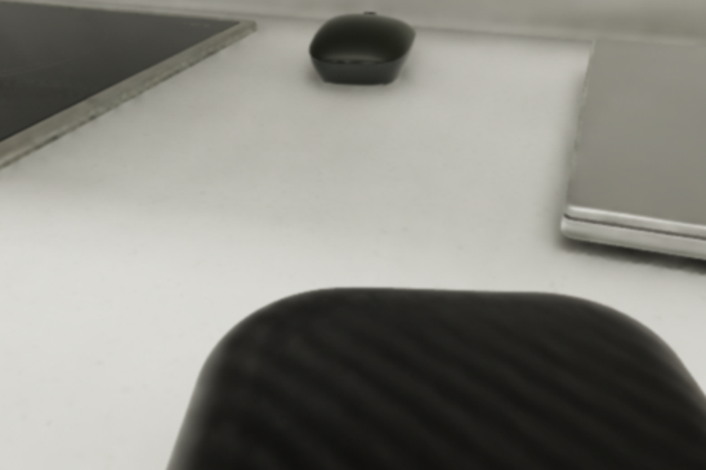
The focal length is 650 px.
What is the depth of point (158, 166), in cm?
29.5
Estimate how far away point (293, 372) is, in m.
0.08
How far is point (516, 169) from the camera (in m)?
0.29
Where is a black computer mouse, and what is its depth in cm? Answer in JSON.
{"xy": [359, 44], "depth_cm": 37.6}
